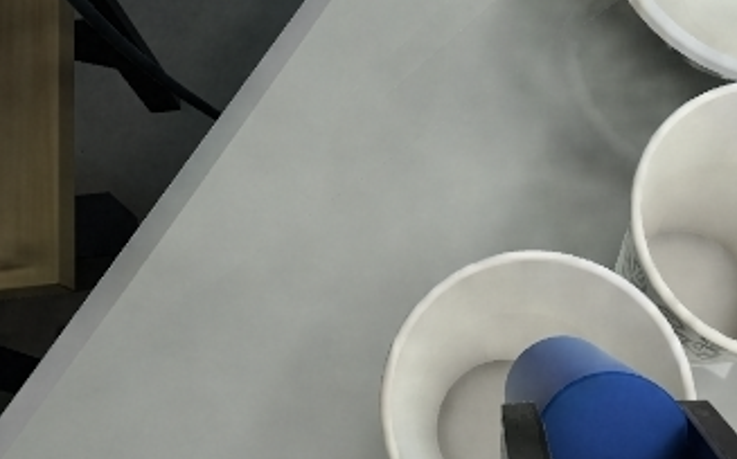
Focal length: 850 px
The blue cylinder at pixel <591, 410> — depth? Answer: 15.0 cm.
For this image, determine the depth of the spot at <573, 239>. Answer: 36.6 cm.
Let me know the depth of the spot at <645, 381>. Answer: 15.0 cm.
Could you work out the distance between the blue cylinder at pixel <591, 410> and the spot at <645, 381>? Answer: 1.1 cm.
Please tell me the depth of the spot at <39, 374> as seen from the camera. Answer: 36.7 cm.
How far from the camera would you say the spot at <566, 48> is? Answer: 39.4 cm.
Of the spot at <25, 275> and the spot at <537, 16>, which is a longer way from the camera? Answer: The spot at <25, 275>.
